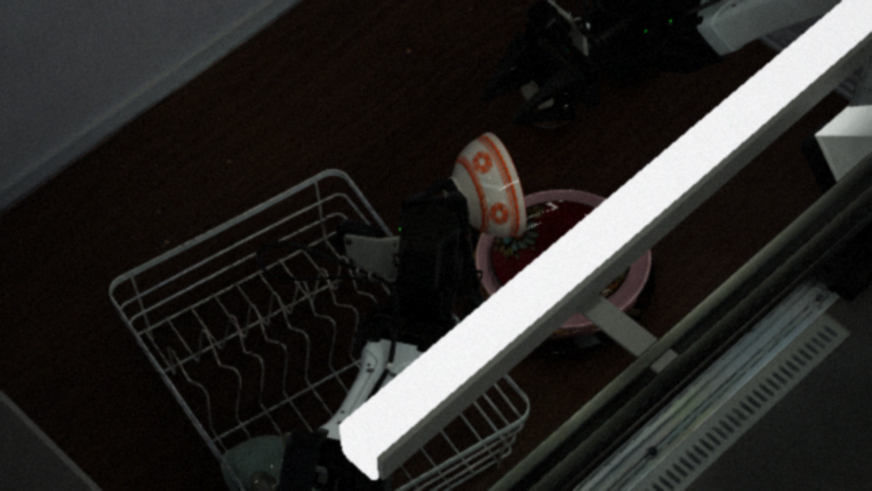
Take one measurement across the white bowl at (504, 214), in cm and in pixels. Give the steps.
Physical size ≈ 10.6 cm
Edge pixels: (469, 143), (511, 235)
Apparent size = √((511 - 469)² + (235 - 143)²) = 101 px
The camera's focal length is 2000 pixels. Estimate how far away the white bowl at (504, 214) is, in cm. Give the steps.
Depth = focal length × physical size / apparent size = 2000 × 10.6 / 101 = 209.9 cm
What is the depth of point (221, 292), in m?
2.313
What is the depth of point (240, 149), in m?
2.469
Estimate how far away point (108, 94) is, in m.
2.504
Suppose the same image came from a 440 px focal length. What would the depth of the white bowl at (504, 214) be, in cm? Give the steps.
Depth = focal length × physical size / apparent size = 440 × 10.6 / 101 = 46.2 cm
